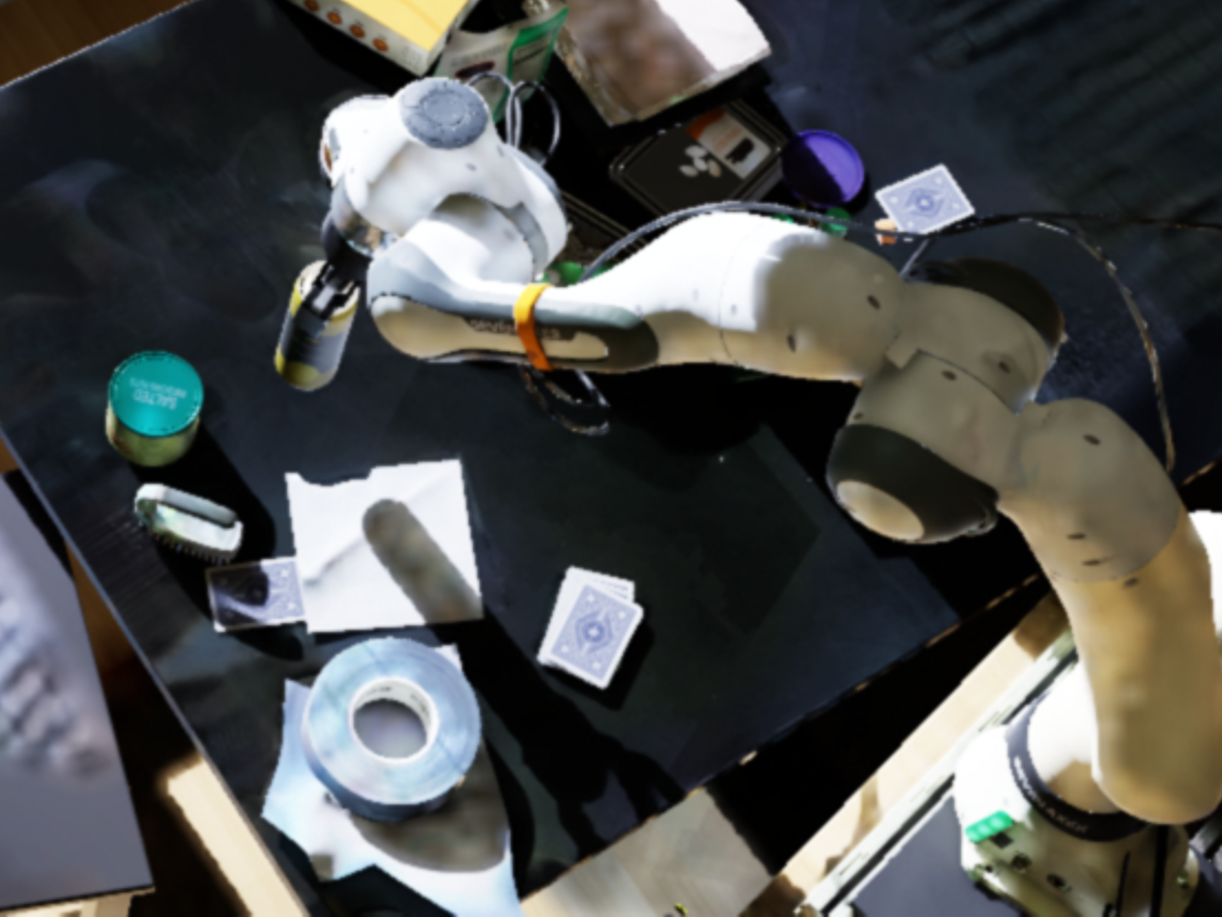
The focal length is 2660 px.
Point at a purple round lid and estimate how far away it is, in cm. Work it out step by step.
Pixel: (820, 180)
Opposite edges: (780, 156), (861, 183)
Span in pixels = √((861 - 780)² + (183 - 156)²) = 85 px
True span ≈ 8.8 cm
Distance = focal length × true span / span in pixels = 2660 × 8.8 / 85 = 275.4 cm
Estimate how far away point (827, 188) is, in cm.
272.1
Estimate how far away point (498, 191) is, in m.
2.061
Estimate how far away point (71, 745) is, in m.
2.632
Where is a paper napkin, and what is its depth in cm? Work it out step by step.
Pixel: (414, 535)
Opposite edges: (296, 554), (470, 538)
Span in pixels = √((470 - 296)² + (554 - 538)²) = 175 px
True span ≈ 16.6 cm
Distance = focal length × true span / span in pixels = 2660 × 16.6 / 175 = 252.3 cm
